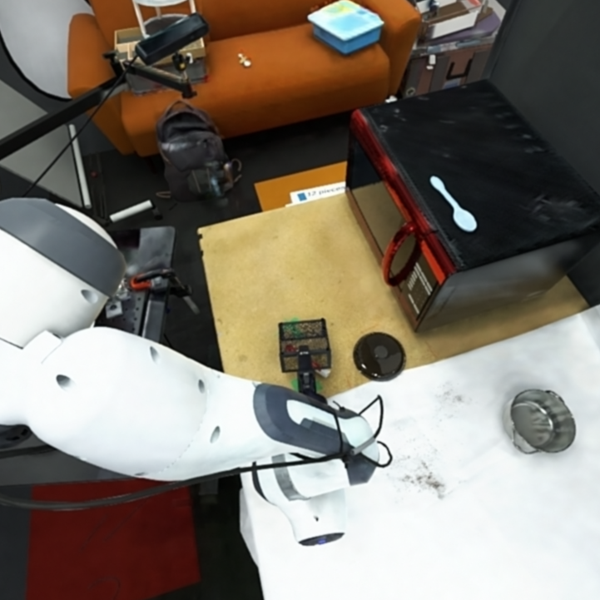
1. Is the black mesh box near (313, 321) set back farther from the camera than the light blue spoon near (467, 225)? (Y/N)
Y
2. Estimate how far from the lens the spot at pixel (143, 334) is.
approximately 78.8 centimeters
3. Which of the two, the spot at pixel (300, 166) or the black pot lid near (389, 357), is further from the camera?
the spot at pixel (300, 166)
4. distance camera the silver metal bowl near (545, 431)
approximately 75.8 centimeters
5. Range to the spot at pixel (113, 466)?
approximately 27.6 centimeters
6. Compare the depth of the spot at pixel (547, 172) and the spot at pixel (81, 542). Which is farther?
the spot at pixel (81, 542)
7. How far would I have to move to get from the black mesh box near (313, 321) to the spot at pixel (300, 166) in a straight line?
approximately 162.1 centimeters
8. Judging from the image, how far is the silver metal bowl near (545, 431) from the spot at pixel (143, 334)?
approximately 88.6 centimeters
